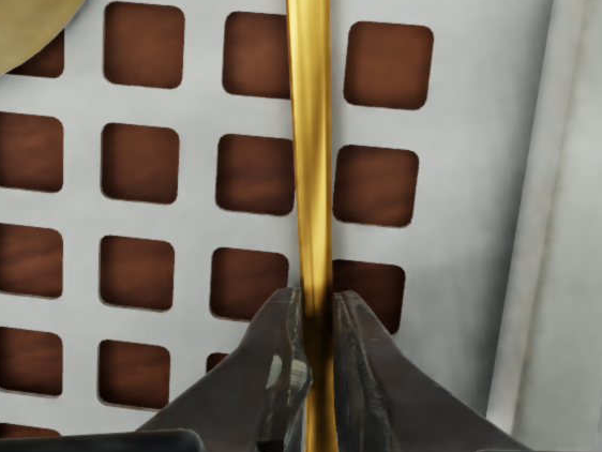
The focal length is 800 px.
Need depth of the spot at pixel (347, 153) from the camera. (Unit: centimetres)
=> 15.0 centimetres
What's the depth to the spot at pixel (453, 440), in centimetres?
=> 8.1 centimetres
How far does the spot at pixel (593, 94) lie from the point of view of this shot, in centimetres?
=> 11.5 centimetres
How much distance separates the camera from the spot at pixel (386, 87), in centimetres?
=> 14.6 centimetres
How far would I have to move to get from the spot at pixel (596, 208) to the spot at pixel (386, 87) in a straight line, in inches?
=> 1.8 inches
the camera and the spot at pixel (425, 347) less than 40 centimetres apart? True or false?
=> True
